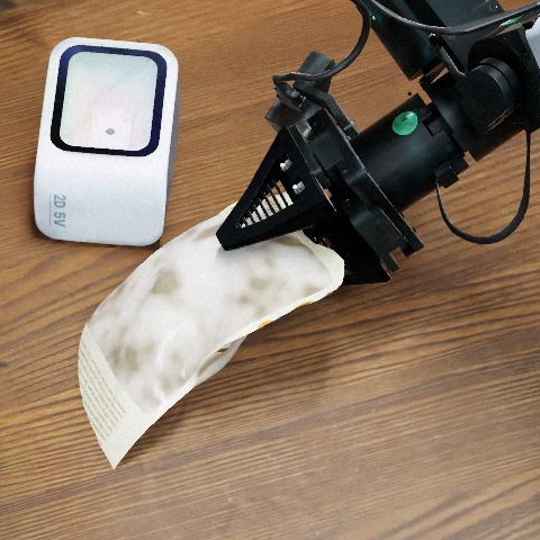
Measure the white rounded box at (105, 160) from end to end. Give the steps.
True span: about 13.9 cm
Edges: (97, 242), (117, 40)
Apparent span = sqrt((117 - 97)^2 + (242 - 40)^2) = 203 px
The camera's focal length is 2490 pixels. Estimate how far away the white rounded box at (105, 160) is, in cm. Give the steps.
Depth = focal length * true span / apparent span = 2490 * 13.9 / 203 = 170.5 cm
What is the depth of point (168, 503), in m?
1.55
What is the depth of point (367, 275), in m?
1.60
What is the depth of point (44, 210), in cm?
167.9
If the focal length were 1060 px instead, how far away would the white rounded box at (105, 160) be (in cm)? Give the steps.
Depth = focal length * true span / apparent span = 1060 * 13.9 / 203 = 72.6 cm
